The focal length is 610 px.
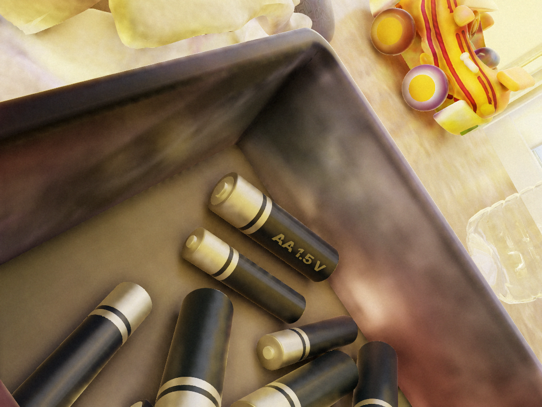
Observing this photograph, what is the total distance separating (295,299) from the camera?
191 mm

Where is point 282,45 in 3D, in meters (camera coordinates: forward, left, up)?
(0.185, -0.004, 0.048)

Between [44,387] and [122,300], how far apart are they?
0.03 m

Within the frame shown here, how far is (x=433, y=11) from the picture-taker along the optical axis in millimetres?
396

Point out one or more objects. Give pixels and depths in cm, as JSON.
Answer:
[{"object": "large battery", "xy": [241, 202], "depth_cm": 18.9}, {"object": "small battery", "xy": [207, 248], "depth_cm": 17.2}, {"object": "orange toy", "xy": [447, 34], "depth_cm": 39.8}]

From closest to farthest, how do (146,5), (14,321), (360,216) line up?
(14,321) → (146,5) → (360,216)

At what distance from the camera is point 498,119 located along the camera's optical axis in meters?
0.65

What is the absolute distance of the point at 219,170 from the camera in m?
0.21

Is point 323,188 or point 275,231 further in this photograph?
point 323,188

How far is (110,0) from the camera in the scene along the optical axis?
152 mm

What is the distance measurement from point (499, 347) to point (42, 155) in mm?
173

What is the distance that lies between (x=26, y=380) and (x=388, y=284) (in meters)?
0.14

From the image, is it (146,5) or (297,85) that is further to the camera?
(297,85)

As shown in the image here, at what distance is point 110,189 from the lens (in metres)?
0.15

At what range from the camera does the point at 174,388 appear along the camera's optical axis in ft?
0.42

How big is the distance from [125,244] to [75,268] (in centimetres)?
1.8

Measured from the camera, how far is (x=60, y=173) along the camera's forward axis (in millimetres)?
122

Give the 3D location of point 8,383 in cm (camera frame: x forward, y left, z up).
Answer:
(12.3, 5.3, -3.6)
